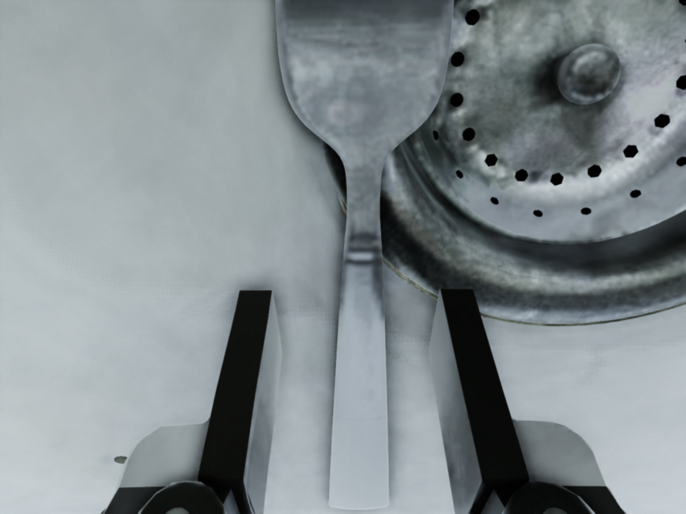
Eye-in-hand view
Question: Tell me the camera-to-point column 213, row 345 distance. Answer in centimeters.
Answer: 11.3 cm

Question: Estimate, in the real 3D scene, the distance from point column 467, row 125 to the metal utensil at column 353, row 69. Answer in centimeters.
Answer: 5.4 cm

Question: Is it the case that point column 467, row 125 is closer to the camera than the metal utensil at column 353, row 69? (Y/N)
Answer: N

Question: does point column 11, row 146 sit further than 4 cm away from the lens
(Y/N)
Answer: Y

